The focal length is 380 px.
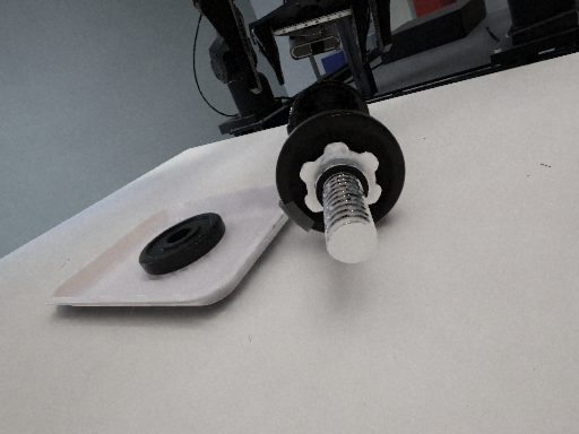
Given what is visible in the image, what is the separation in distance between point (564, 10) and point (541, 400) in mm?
532

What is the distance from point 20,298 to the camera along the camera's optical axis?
0.500 meters

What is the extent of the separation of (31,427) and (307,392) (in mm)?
196

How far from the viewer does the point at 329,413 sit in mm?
170

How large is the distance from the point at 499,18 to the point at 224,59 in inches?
29.04

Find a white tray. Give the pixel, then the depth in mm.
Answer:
[97, 286], 416 mm

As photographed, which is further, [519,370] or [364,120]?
[364,120]

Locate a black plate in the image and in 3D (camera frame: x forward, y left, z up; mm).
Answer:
(160, 255), at (376, 128, -39)

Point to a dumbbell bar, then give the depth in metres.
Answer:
(340, 225), 0.189 metres

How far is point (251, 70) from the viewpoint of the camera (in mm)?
297

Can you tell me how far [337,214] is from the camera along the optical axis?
19.6cm

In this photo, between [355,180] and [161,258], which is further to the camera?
[161,258]

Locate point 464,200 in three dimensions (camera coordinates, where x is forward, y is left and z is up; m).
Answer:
(0.276, -0.127, 0.012)

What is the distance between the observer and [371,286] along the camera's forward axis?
0.769 feet

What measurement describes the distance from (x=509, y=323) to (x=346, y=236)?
0.083m

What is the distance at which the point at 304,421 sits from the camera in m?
0.171

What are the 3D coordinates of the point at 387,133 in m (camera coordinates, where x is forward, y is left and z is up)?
(0.261, -0.067, 0.057)

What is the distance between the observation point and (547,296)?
177mm

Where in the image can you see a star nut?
(361, 167)

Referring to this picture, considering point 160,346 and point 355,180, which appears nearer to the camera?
point 355,180

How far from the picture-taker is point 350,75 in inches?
46.76
